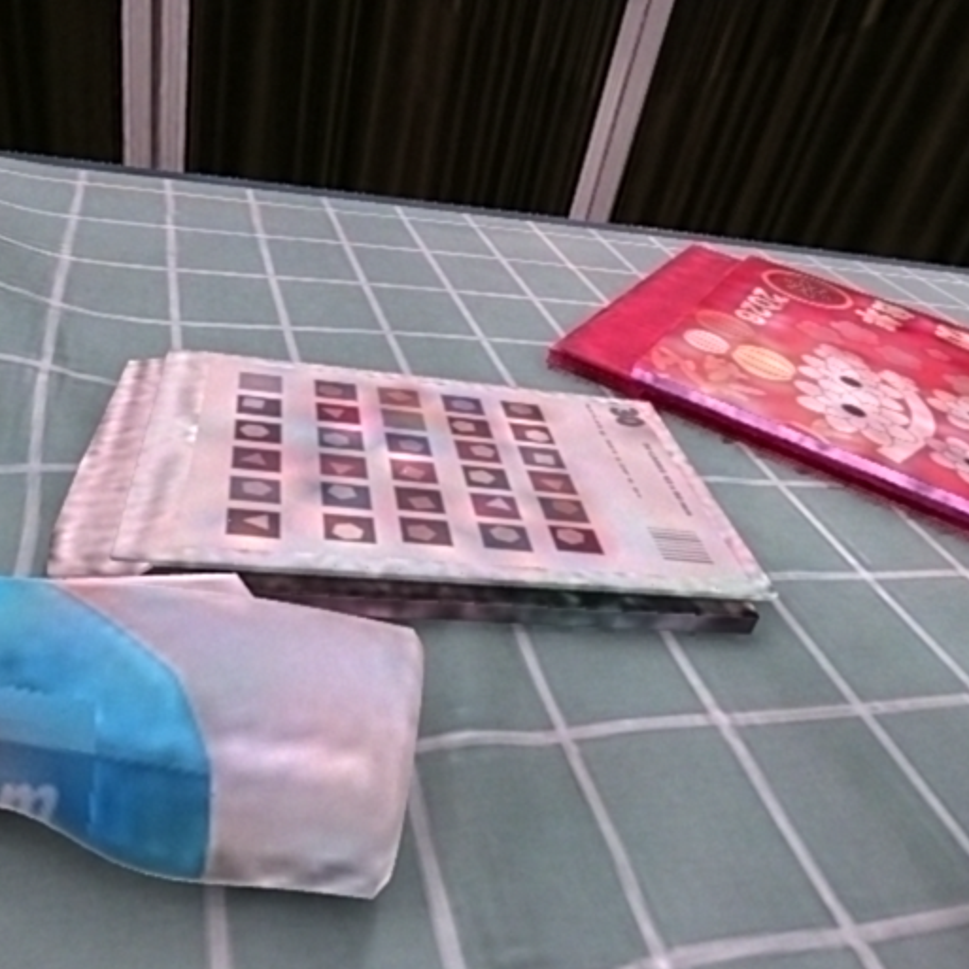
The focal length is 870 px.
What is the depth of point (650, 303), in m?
0.40
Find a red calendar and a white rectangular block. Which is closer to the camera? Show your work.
Red calendar: at (966, 461), depth ~ 30.8 cm
White rectangular block: at (182, 446), depth ~ 21.8 cm
Comparison: 21.8 < 30.8
Closer: white rectangular block
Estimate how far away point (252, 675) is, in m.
0.13
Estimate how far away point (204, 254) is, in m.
0.36
